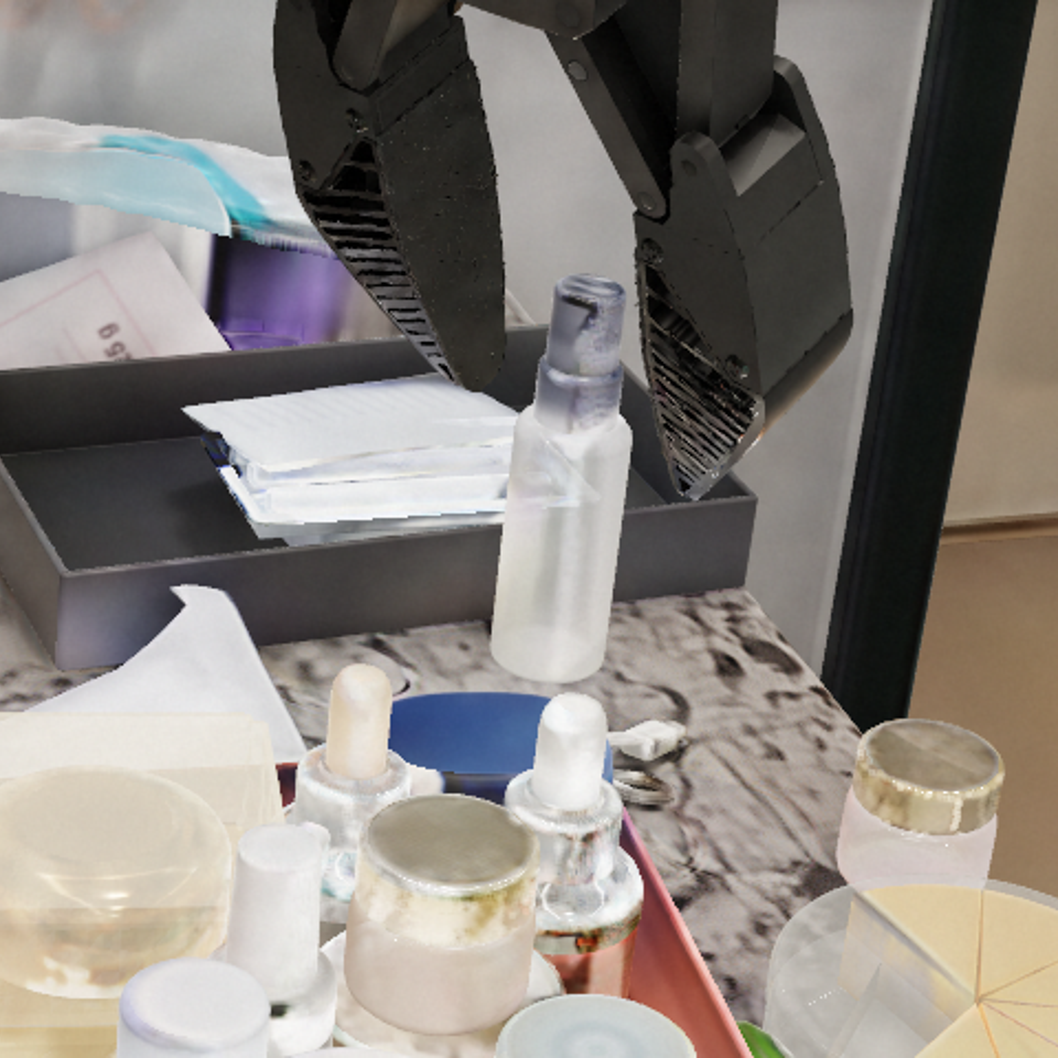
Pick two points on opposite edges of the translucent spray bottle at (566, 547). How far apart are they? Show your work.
True size ≈ 2.9 cm
Opposite edges: (502, 540), (616, 554)
Apparent size = sqrt((616 - 502)^2 + (554 - 540)^2) = 115 px
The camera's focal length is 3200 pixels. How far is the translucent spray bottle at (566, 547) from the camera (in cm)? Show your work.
Distance = focal length * true size / apparent size = 3200 * 2.9 / 115 = 80.7 cm
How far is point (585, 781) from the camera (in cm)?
63.1
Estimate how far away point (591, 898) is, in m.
0.636
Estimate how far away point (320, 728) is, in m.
0.779
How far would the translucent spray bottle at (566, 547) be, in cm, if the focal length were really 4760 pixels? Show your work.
Distance = focal length * true size / apparent size = 4760 * 2.9 / 115 = 120.0 cm
